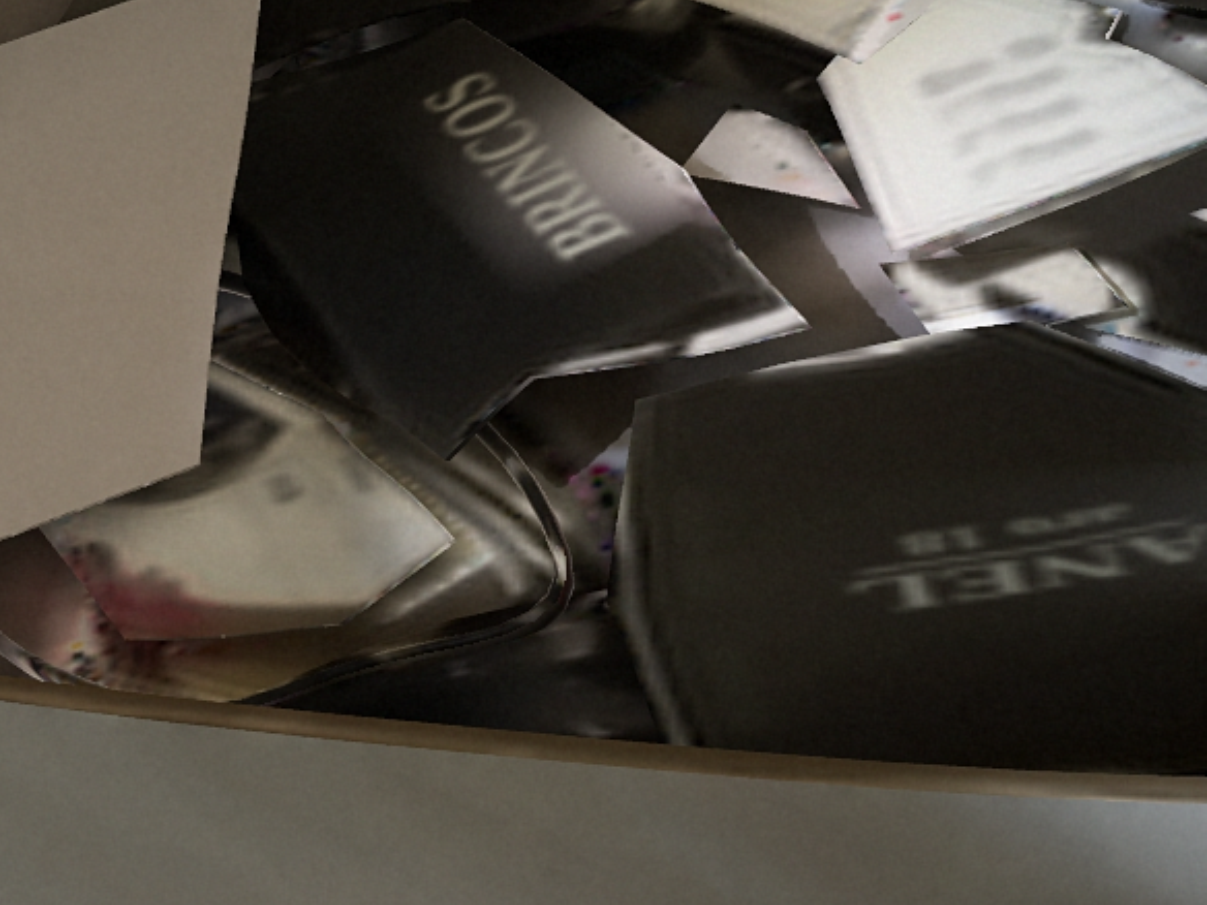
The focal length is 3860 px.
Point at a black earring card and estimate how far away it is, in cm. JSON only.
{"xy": [414, 277], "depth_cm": 42.8}
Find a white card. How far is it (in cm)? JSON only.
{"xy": [949, 160], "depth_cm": 43.6}
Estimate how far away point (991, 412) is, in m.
0.405
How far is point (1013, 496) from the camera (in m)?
0.398
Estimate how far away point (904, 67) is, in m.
0.447
